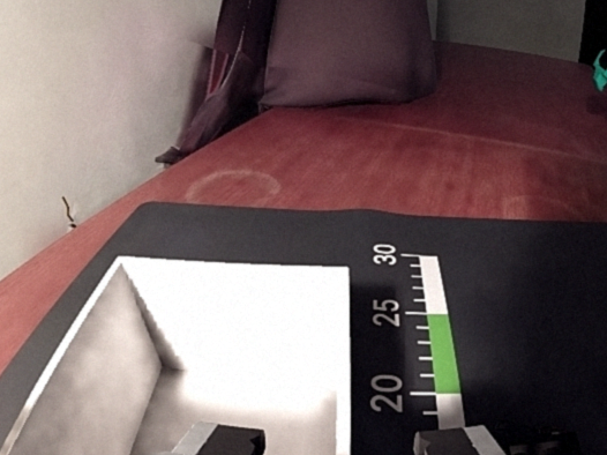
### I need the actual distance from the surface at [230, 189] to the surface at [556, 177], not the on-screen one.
Approximately 29.5 cm.

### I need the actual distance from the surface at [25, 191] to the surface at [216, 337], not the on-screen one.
Approximately 20.9 cm.

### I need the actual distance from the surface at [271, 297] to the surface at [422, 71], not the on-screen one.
Approximately 51.3 cm.

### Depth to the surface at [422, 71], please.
55.3 cm.

